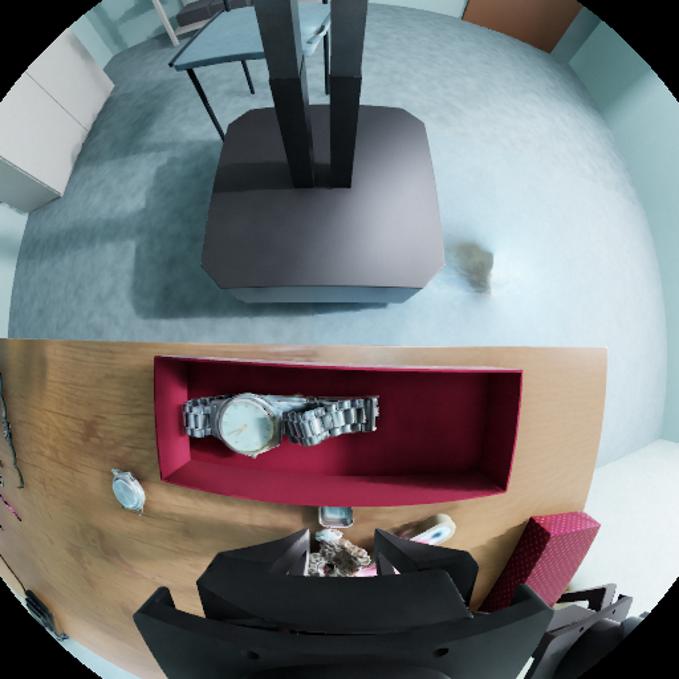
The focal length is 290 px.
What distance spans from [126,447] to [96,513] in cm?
9.0

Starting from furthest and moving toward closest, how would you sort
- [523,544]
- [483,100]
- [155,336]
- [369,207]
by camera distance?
[483,100], [155,336], [369,207], [523,544]

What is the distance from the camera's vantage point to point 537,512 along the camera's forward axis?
0.482 ft

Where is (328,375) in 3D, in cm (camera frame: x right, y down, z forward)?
(-0.6, 1.9, 14.7)

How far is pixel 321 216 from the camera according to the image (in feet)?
2.126

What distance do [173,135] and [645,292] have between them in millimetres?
2570

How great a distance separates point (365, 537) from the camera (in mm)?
145

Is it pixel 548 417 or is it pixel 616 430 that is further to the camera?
pixel 616 430

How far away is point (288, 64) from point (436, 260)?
20.89 inches

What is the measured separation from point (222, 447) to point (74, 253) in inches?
57.58

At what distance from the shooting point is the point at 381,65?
95.0 cm

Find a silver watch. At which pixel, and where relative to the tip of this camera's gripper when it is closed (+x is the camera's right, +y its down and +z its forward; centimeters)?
(235, 414), offset (-5.4, -6.9, 0.8)

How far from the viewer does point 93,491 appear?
14.2cm

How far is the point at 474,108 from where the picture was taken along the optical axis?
94.4cm

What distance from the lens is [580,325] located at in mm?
898

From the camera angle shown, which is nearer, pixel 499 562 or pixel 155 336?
pixel 499 562

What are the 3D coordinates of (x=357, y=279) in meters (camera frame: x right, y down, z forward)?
(0.041, -0.138, 0.642)

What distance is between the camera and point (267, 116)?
2.173 ft
